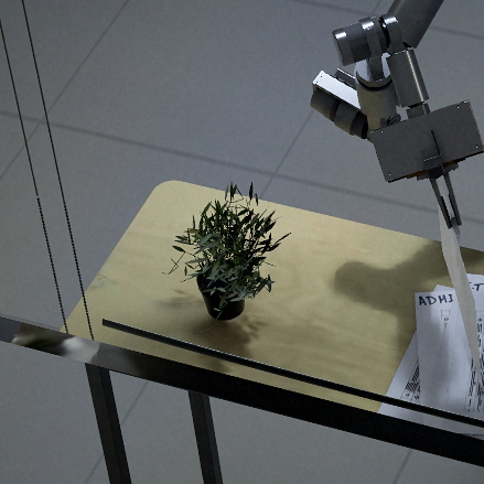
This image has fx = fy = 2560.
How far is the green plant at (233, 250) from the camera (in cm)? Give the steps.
Physical size: about 16.9 cm
Opposite edges: (197, 283), (270, 219)
Apparent size = sqrt((270 - 197)^2 + (283 - 219)^2) = 97 px
Distance = focal length * physical size / apparent size = 2560 * 16.9 / 97 = 446.0 cm
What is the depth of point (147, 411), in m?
5.348
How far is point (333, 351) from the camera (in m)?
4.393
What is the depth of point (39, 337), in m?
4.249
